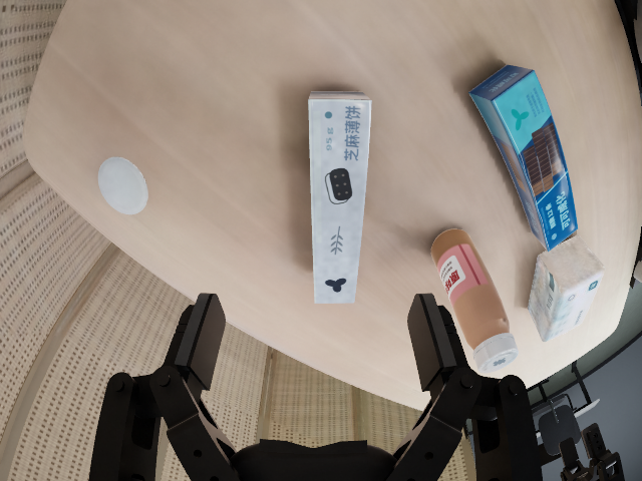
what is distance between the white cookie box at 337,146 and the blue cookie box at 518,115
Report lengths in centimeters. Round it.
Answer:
16 centimeters.
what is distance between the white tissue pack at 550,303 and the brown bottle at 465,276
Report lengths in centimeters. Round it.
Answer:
21 centimeters.
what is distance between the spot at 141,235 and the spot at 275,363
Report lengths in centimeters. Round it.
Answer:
129 centimeters.
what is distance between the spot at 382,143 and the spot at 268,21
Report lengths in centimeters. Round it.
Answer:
15 centimeters.
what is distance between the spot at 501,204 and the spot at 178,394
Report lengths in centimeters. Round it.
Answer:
34 centimeters.
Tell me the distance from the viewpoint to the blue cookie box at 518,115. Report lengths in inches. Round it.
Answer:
7 inches.
